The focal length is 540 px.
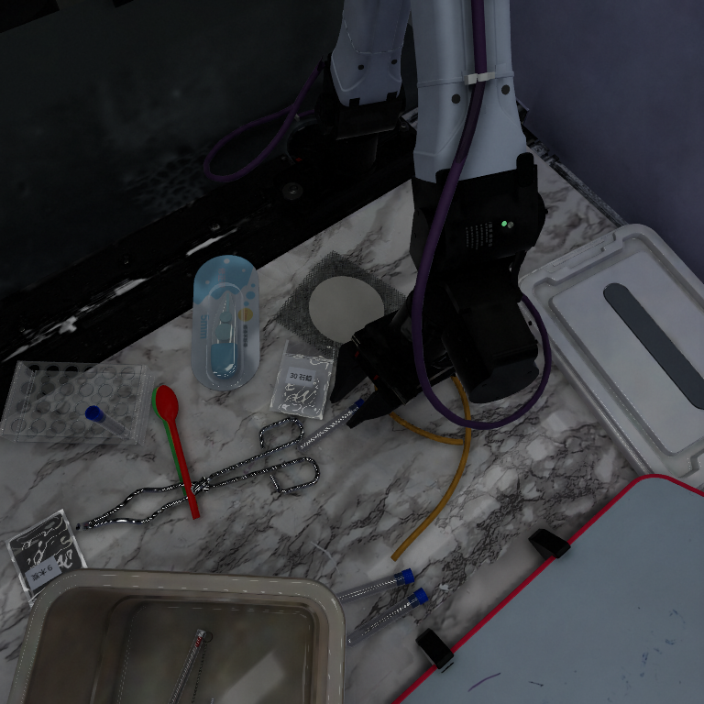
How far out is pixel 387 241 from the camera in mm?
676

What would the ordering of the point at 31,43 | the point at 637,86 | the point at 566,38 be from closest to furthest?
the point at 637,86 < the point at 566,38 < the point at 31,43

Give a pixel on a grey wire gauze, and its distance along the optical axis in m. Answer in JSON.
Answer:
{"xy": [330, 314], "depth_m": 0.618}

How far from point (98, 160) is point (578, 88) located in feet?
2.043

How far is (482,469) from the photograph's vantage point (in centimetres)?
56.9

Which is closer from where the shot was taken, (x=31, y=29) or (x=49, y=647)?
(x=49, y=647)

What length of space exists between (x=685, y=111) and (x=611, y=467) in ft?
1.316

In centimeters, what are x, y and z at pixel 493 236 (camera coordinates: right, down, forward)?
(9.4, -7.6, 36.0)

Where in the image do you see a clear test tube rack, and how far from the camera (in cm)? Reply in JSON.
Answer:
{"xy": [99, 390], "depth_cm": 57.7}

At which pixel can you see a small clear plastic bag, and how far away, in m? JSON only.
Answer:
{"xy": [301, 387], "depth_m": 0.586}

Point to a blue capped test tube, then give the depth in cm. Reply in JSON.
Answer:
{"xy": [304, 444], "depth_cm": 55.9}

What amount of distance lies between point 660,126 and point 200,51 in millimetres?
623

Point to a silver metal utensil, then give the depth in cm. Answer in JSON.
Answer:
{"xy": [205, 487], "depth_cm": 54.1}

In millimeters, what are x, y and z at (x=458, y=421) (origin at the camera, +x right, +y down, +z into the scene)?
(79, 51, 404)

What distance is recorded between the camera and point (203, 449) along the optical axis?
0.563 metres

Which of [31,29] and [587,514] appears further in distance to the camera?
[31,29]

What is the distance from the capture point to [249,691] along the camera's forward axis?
477mm

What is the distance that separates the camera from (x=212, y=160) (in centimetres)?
71.1

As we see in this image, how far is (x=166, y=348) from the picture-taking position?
0.605m

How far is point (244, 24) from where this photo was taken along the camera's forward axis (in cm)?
81.6

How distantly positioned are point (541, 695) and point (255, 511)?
29.1cm

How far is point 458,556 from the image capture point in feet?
1.751
